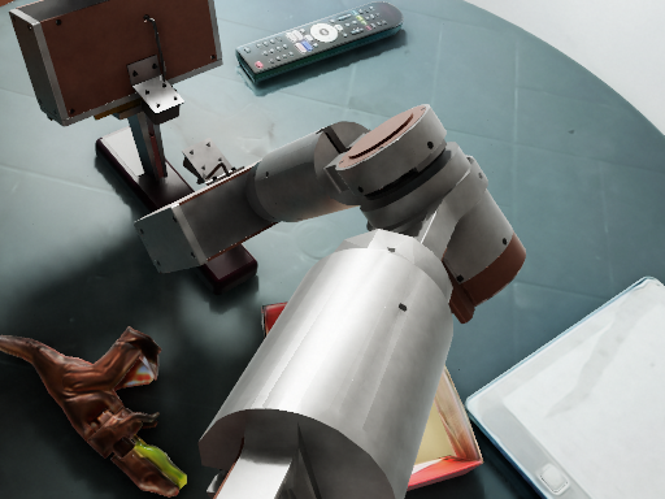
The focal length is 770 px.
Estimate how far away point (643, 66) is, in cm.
92.7
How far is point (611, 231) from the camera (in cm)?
79.6
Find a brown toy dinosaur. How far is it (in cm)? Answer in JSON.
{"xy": [83, 389], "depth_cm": 56.1}
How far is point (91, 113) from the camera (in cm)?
60.8
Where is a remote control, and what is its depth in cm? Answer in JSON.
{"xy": [347, 26], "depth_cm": 88.5}
